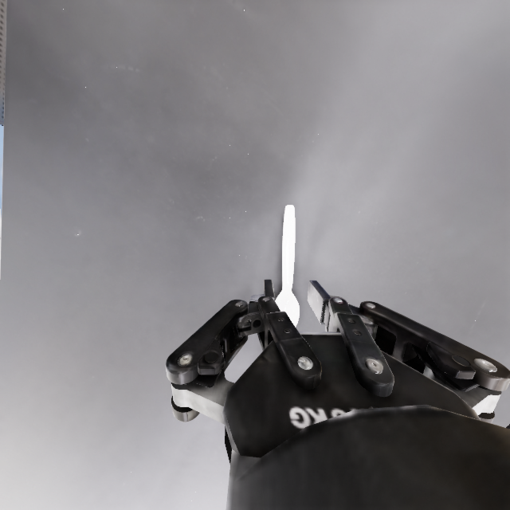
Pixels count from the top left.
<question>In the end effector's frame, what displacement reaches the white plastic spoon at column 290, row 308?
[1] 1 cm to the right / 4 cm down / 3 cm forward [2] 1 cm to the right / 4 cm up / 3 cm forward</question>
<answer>[1]</answer>
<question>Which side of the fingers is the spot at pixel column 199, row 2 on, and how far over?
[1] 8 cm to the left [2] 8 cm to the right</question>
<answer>[1]</answer>
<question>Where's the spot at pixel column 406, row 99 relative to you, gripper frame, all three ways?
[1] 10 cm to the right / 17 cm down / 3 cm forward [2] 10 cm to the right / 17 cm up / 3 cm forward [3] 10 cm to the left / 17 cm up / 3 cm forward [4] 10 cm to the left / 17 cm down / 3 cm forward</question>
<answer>[2]</answer>
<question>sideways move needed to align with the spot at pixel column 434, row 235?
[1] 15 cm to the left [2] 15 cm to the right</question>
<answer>[2]</answer>
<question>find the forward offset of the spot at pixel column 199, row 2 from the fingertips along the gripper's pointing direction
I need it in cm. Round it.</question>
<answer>3 cm</answer>
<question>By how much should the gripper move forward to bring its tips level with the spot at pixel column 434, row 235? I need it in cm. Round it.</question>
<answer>3 cm</answer>
